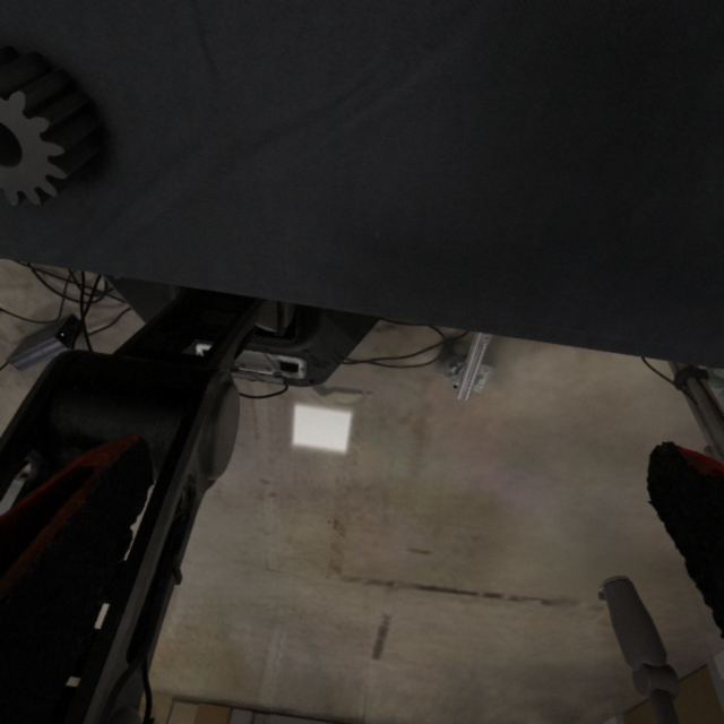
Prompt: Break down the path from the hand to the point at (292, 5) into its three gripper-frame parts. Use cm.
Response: Left 3 centimetres, up 9 centimetres and forward 11 centimetres

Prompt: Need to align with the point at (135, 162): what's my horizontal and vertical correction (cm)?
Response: Left 9 centimetres and up 4 centimetres

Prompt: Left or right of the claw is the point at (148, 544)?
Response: Left

